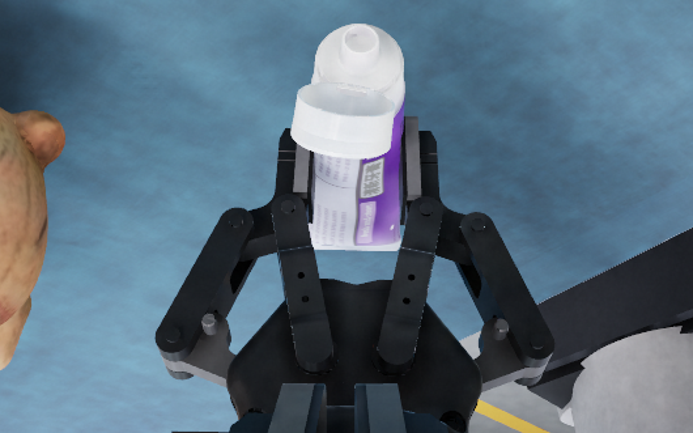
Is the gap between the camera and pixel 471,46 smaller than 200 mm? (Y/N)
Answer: N
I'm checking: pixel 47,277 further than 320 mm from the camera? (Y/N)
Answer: Y
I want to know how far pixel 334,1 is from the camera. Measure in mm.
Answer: 421
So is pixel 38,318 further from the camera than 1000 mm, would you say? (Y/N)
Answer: N
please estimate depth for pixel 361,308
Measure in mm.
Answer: 330
